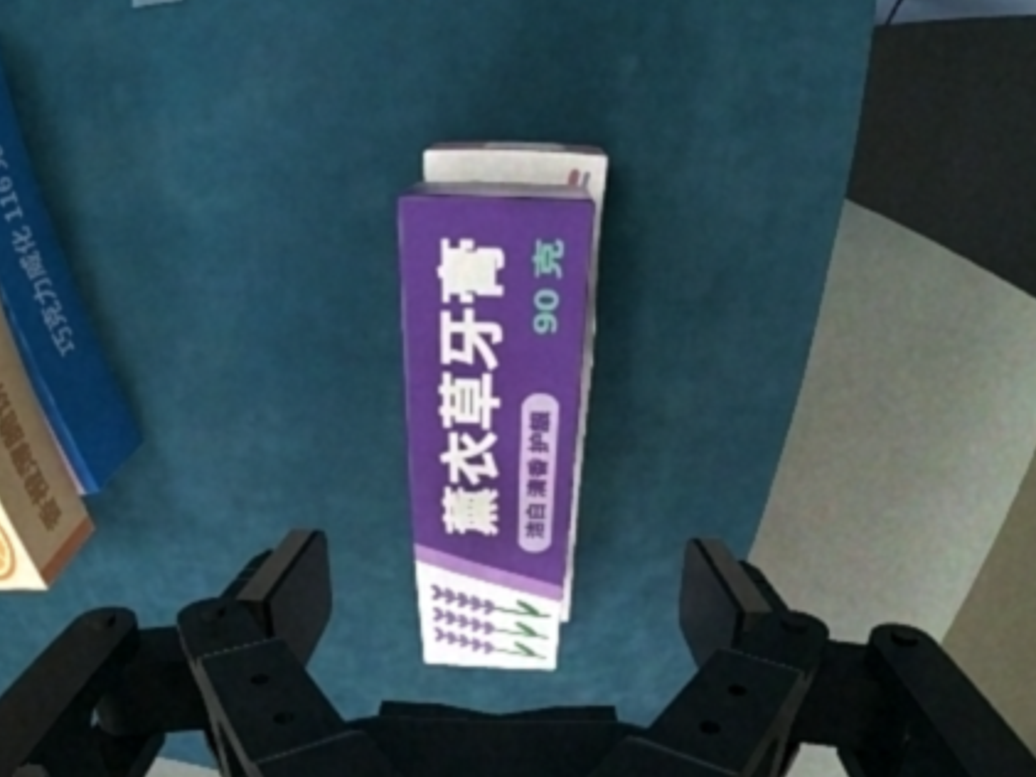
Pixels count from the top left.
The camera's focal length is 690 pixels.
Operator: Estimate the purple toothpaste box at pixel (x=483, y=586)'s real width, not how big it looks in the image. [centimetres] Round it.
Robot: Just about 5cm.
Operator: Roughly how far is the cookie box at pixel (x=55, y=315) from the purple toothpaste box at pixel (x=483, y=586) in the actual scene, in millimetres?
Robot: The distance is about 214mm.
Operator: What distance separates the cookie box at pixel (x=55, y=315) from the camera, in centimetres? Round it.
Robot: 24cm or so.
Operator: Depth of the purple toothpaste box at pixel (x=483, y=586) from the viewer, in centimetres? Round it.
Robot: Looks like 25cm.
